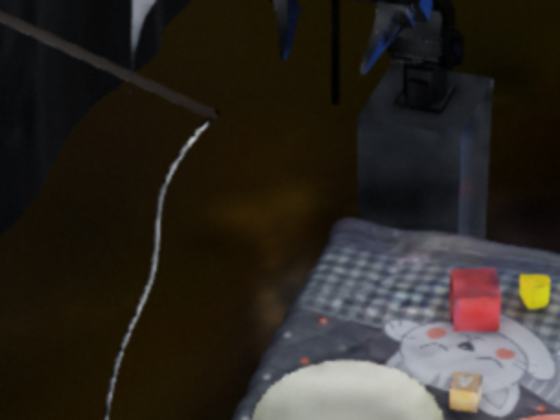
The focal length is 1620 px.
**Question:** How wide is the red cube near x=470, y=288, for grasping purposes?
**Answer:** 0.05 m.

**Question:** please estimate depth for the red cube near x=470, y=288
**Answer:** 1.77 m.

